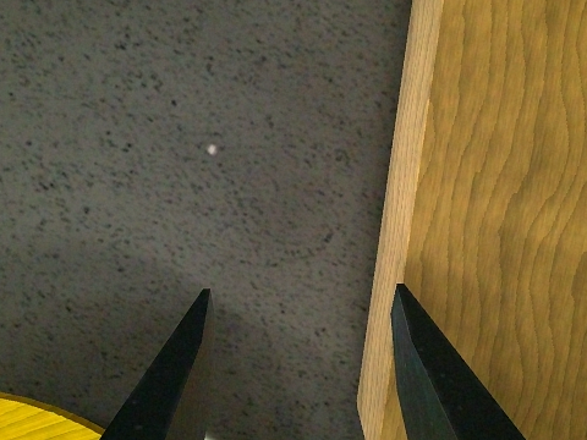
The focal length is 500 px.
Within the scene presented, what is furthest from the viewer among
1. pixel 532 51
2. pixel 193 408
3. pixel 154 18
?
pixel 154 18

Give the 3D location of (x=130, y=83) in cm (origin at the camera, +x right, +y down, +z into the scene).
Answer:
(-5.8, -4.8, 17.7)

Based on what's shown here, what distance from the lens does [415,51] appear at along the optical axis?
155 millimetres

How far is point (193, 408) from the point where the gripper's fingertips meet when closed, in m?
0.031

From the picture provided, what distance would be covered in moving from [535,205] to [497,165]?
0.015m

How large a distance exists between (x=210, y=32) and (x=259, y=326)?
0.349 ft

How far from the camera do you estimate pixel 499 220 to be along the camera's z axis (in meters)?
0.133

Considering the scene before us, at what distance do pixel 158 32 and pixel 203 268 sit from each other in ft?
0.278

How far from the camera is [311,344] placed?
0.606ft

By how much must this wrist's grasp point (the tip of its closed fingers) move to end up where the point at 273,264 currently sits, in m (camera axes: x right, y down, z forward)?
(-0.010, -0.002, 0.076)

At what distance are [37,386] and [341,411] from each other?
114mm

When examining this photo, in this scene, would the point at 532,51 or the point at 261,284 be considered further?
the point at 261,284

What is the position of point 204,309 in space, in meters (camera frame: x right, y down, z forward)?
(-0.017, 0.017, 0.098)

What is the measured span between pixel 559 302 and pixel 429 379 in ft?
0.242

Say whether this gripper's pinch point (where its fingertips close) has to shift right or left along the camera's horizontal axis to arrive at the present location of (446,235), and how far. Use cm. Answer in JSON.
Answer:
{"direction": "right", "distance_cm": 3.9}

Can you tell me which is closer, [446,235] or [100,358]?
[446,235]

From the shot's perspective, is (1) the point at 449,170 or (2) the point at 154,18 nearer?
(1) the point at 449,170

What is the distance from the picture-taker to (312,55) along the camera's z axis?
17.6 cm

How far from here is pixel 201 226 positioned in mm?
181

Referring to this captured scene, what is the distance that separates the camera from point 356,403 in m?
0.183

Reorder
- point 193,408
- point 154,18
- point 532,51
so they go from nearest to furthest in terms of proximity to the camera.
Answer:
point 193,408 < point 532,51 < point 154,18

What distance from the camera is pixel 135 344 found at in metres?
0.186

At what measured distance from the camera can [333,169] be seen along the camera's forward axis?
17.9 centimetres

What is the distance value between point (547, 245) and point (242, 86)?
11.0 cm

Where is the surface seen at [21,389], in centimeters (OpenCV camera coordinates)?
(-10.1, 6.3, 18.8)

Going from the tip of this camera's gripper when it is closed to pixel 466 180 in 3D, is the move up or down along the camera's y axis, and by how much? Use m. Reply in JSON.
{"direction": "up", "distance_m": 0.029}

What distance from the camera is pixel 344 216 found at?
18.0 cm
